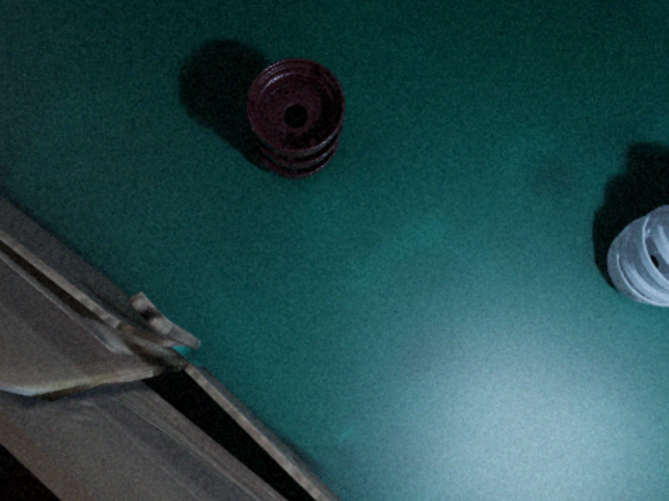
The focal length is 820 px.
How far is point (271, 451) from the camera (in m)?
0.37
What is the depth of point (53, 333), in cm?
33.1
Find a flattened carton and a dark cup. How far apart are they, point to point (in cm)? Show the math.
Flattened carton: at (38, 355), depth ≈ 28.2 cm
Dark cup: at (309, 80), depth ≈ 51.2 cm
Offset across the image ≈ 16.7 cm
Depth offset = 51.2 − 28.2 = 23.0 cm
Straight-line distance = √(offset across the image² + depth offset²) = √(16.7² + 23.0²) = 28.4 cm
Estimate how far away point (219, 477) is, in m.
0.31
